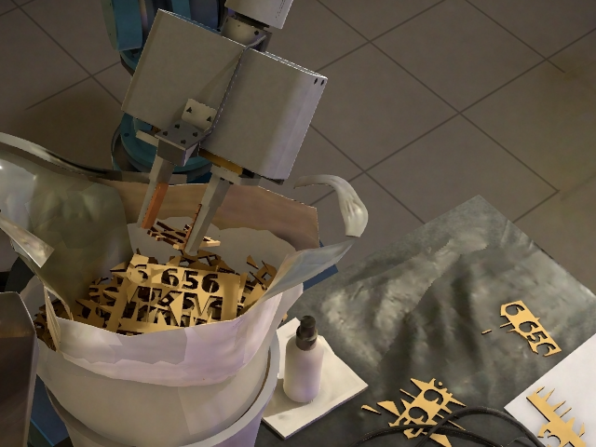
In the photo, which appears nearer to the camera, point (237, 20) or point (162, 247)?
point (237, 20)

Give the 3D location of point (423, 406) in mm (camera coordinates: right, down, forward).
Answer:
(123, 179, 1278)

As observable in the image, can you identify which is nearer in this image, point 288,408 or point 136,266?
point 136,266

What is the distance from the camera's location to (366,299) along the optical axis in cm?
136.4

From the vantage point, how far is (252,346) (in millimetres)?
1040

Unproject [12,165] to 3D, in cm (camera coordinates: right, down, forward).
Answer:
(-22.6, -4.6, 103.6)

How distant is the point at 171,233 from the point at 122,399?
14.0cm

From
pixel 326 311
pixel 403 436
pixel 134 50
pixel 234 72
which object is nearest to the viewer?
pixel 234 72

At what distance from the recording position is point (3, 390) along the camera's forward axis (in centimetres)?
97.8

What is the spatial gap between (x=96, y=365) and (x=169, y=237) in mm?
115

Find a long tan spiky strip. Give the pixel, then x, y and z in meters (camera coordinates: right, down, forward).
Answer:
[557, 427], at (0.252, 0.199, 1.269)

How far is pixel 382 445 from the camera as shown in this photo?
125.2 cm

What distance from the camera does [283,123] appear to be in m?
0.95

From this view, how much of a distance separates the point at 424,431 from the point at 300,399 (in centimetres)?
12.4

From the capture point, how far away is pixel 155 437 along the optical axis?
1058mm

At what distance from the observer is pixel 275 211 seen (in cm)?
109.0

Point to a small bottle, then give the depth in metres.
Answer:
[306,386], 1.244 metres

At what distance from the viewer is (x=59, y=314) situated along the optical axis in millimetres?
1084

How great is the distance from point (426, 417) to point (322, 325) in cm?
14.6
